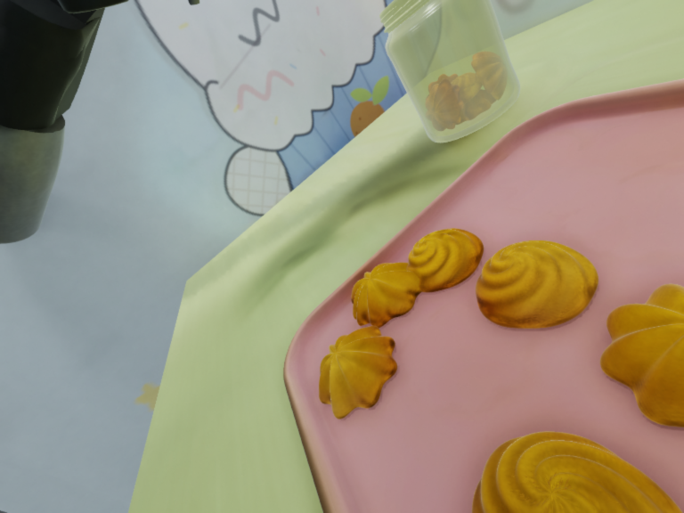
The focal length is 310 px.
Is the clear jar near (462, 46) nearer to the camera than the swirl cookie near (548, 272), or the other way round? the swirl cookie
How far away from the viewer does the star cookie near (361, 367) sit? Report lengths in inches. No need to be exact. approximately 5 in
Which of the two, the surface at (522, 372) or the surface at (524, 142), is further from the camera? the surface at (524, 142)
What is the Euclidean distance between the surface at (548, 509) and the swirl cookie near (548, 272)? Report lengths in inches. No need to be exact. approximately 3 in
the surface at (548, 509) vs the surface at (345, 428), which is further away the surface at (345, 428)
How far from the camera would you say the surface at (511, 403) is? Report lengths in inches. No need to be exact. approximately 4 in
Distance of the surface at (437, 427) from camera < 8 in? yes
